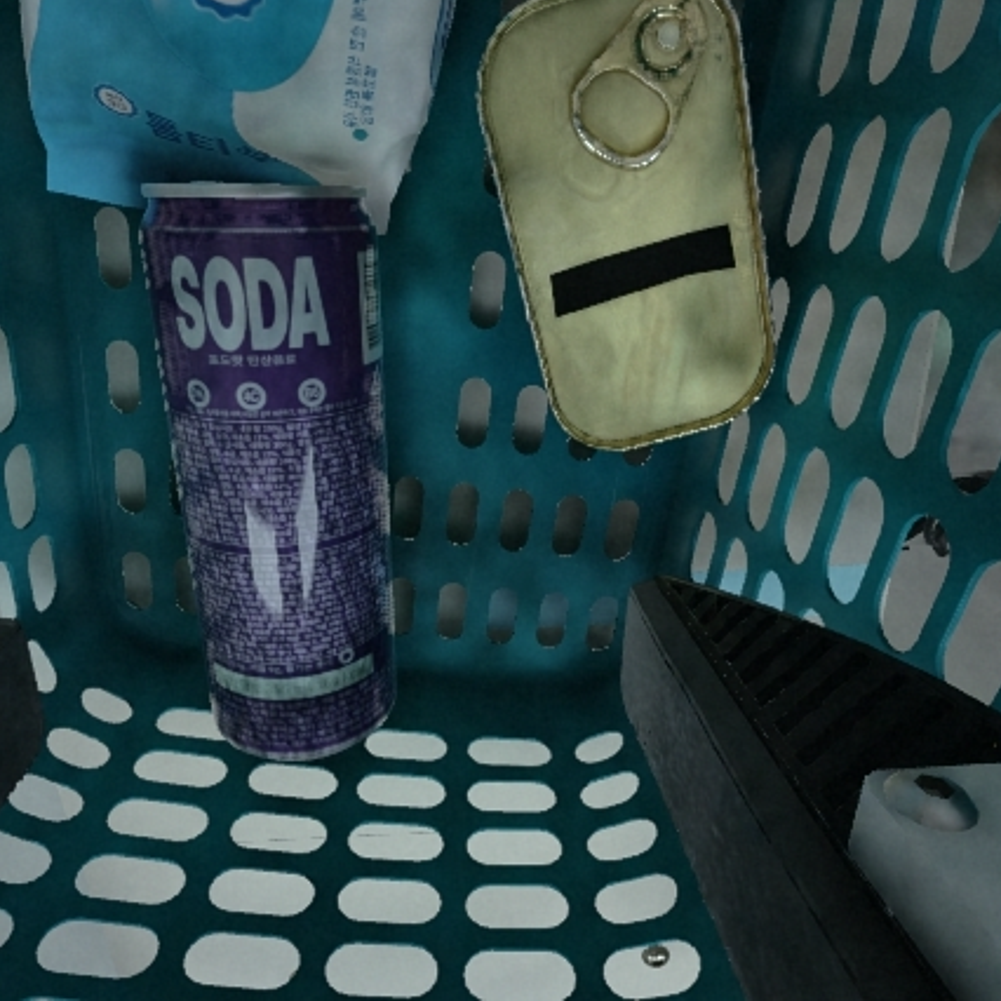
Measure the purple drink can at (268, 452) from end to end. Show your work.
Actual size: about 15.0 cm
Opposite edges: (255, 183), (283, 761)
Size in pixels = sqrt((283 - 255)^2 + (761 - 183)^2) = 579 px
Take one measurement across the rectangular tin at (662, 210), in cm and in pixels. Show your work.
Actual size: about 5.7 cm
Opposite edges: (505, 229), (761, 199)
Size in pixels = sqrt((761 - 505)^2 + (229 - 199)^2) = 258 px
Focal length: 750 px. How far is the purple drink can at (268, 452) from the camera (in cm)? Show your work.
Depth = focal length * actual size / size in pixels = 750 * 15.0 / 579 = 19.4 cm
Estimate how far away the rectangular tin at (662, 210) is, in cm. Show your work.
Depth = focal length * actual size / size in pixels = 750 * 5.7 / 258 = 16.6 cm
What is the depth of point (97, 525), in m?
0.25
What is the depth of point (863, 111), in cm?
15.7
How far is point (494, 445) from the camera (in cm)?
23.7
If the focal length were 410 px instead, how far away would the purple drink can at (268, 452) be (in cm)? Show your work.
Depth = focal length * actual size / size in pixels = 410 * 15.0 / 579 = 10.6 cm
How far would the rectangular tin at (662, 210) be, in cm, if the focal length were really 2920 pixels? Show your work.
Depth = focal length * actual size / size in pixels = 2920 * 5.7 / 258 = 64.5 cm
